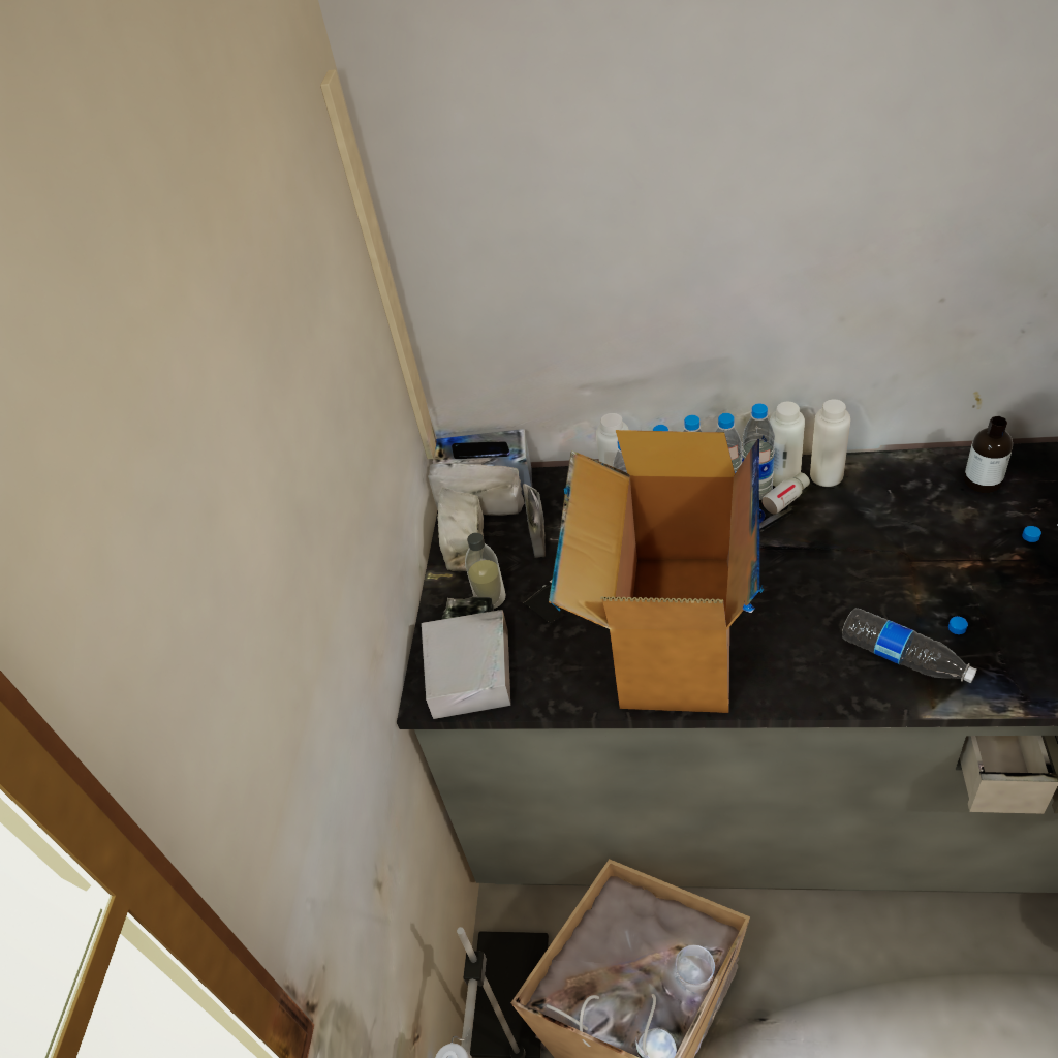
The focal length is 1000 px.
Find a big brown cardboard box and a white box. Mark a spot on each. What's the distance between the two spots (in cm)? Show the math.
Big brown cardboard box: at (695, 524), depth ~ 187.8 cm
White box: at (478, 658), depth ~ 178.2 cm
Offset across the image ~ 46.9 cm
Depth offset = 187.8 - 178.2 = 9.6 cm
Distance = sqrt(offset across the image**2 + depth offset**2) = sqrt(46.9**2 + 9.6**2) = 47.9 cm
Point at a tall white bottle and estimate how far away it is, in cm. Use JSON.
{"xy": [827, 444], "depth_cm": 196.0}
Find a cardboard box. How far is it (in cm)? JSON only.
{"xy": [558, 1038], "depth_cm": 198.3}
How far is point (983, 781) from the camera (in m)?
1.669
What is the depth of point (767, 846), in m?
2.077
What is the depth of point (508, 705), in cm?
177.9
